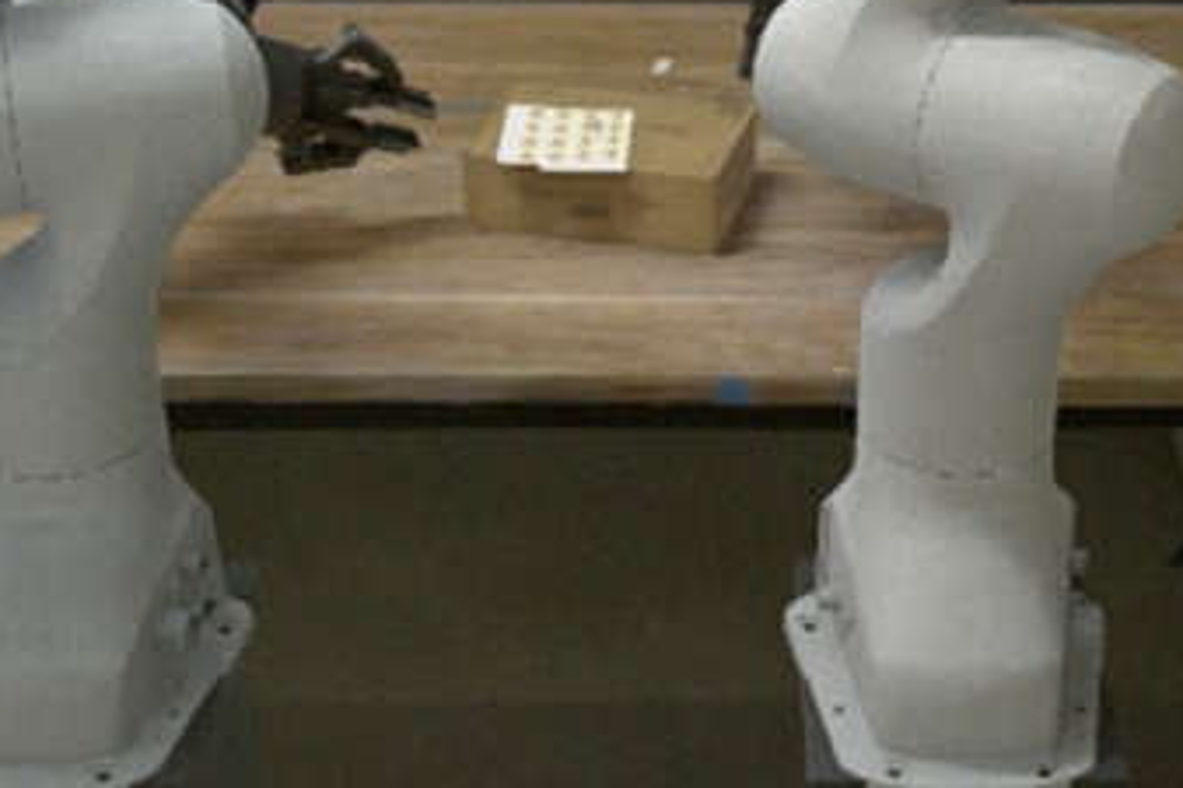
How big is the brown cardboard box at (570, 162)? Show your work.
Real span ≈ 23.8 cm
Edges: (462, 150), (751, 182)
Span in the image = √((751 − 462)² + (182 − 150)²) = 291 px
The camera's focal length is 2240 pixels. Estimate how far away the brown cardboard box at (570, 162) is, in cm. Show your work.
Distance from the camera = focal length × real span / span in the image = 2240 × 23.8 / 291 = 183.2 cm
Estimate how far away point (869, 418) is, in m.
1.24
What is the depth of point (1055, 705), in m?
1.20
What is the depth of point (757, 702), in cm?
262.5
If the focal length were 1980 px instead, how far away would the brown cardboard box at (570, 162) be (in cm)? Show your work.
Distance from the camera = focal length × real span / span in the image = 1980 × 23.8 / 291 = 161.9 cm
